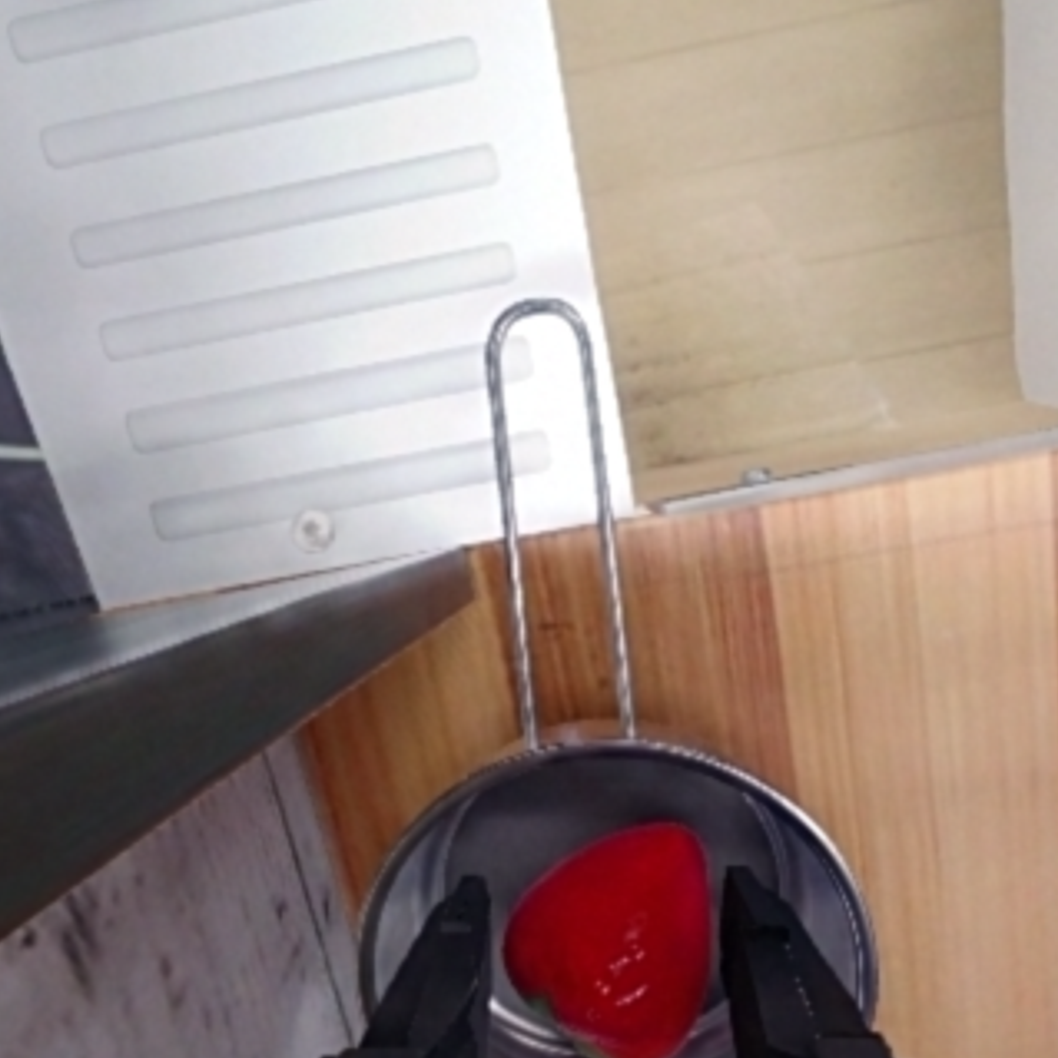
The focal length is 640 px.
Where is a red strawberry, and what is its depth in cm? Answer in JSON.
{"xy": [565, 940], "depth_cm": 11.6}
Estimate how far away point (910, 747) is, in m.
0.14
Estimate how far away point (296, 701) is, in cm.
6.5
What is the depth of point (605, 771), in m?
0.14
